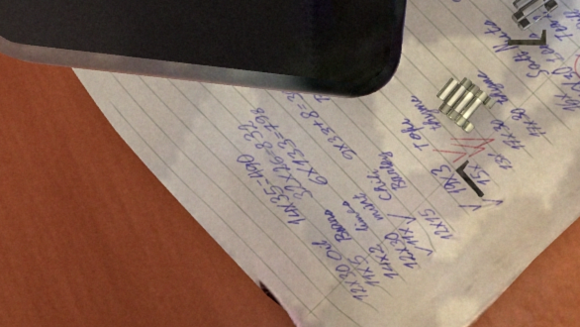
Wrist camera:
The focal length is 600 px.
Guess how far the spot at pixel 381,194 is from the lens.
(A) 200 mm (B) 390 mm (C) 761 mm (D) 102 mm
A
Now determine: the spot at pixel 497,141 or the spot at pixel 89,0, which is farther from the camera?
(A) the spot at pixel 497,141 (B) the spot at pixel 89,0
A
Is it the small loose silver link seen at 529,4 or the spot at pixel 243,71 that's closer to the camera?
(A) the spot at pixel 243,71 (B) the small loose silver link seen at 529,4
A
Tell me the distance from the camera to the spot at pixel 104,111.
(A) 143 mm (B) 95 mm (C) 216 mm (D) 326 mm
C
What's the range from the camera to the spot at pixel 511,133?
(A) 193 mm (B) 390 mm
A
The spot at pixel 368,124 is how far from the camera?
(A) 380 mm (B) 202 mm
B
